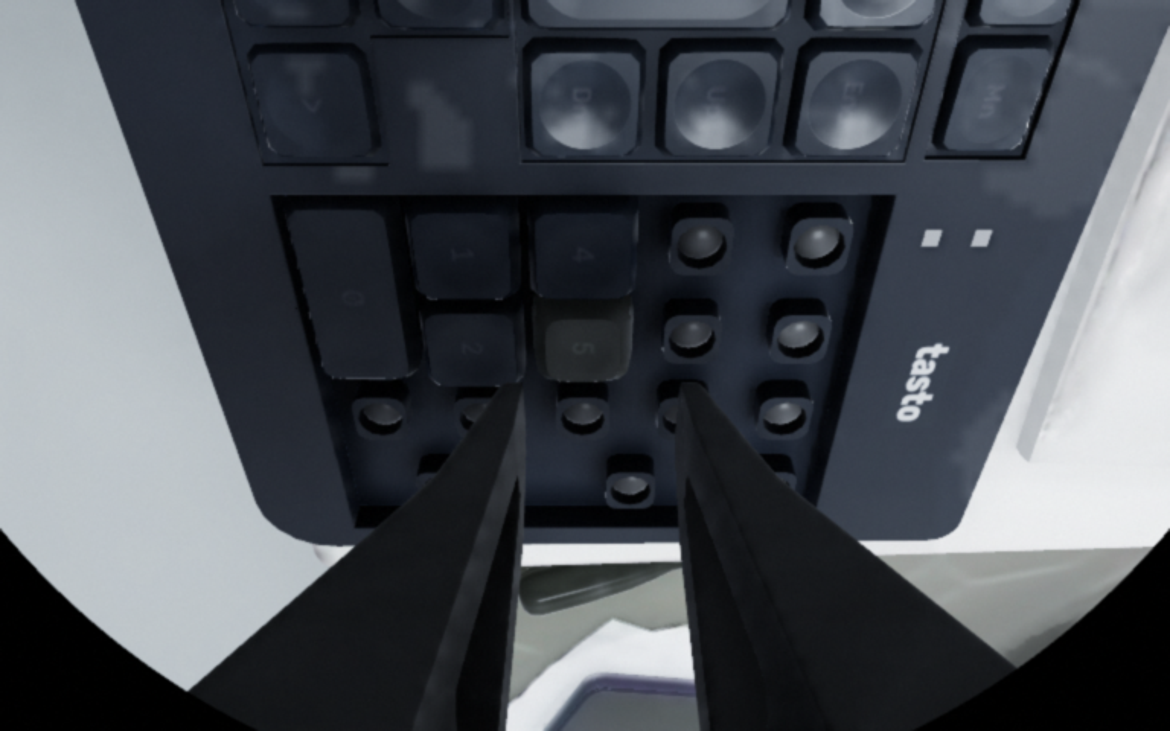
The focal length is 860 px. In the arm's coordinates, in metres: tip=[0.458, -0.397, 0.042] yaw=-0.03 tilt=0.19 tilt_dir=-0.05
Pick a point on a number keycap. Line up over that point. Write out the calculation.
Number keycap: at (573, 241)
Spot straight below the gripper: (581, 347)
Error right in the image ≈ -0.001 m
Error up in the image ≈ 0.021 m
Image right, in the arm's axes = (cos(yaw), sin(yaw)) = (cos(-0.03), sin(-0.03)) = (1.000, -0.030)
Image up, in the arm's axes = (-sin(yaw), cos(yaw)) = (0.030, 1.000)
Move = error right × image right + error up × image up = -0.001 × (1.000, -0.030) + 0.021 × (0.030, 1.000) = (0.000, 0.021) m
New position = tip + move = (0.458, -0.397) + (0.000, 0.021) = (0.458, -0.376) m
Distance to move = √(0.000² + 0.021²) = 0.021 m
Lined up before the move (within 0.02 m)? 0.021 ≥ 0.02, so no
